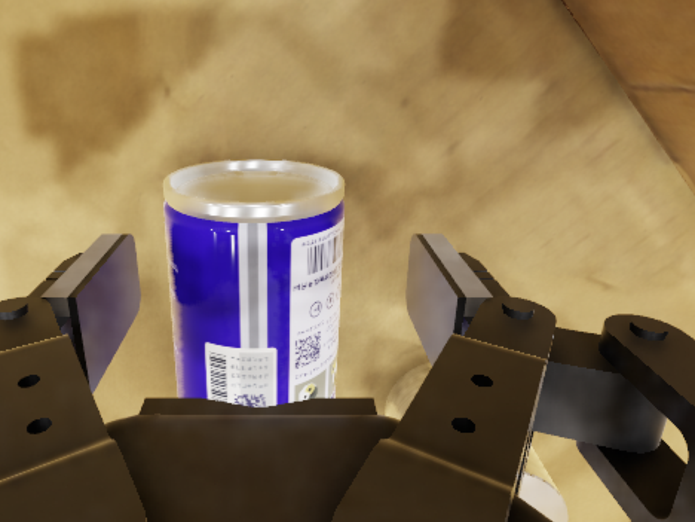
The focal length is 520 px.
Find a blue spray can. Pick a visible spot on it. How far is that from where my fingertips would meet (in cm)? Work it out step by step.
Where the fingertips would meet: pixel (273, 267), depth ≈ 13.5 cm
Blue spray can: pixel (263, 220), depth ≈ 11.0 cm
Ahead = object depth - fingertip depth = 11.0 - 13.5 = -2.5 cm
Right of the fingertips ≈ -0.1 cm
Down from the fingertips ≈ -1.2 cm
Straight-line distance = √(ahead² + right² + down²) = √((-2.5)² + (-0.1)² + (-1.2)²) = 2.8 cm
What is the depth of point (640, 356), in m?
0.076
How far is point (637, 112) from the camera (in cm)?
14.6
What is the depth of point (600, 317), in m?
0.169
